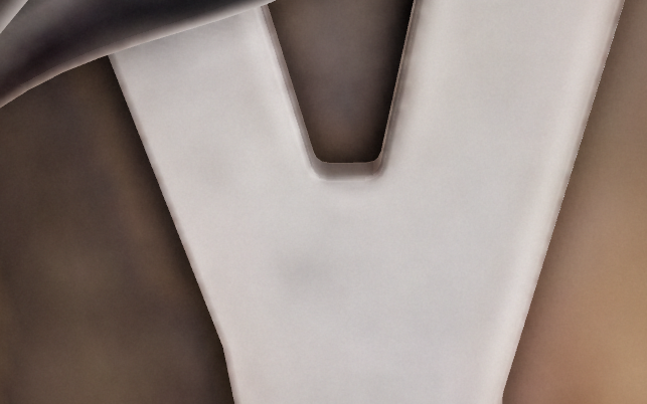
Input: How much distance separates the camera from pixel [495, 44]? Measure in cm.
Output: That's 10.0 centimetres.
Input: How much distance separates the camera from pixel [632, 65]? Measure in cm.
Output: That's 10.5 centimetres.
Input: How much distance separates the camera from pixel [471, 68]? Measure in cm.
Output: That's 10.1 centimetres.
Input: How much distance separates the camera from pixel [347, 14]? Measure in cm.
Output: That's 10.4 centimetres.
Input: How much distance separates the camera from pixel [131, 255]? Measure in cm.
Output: That's 11.3 centimetres.
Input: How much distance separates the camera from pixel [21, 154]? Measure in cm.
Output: That's 11.0 centimetres.
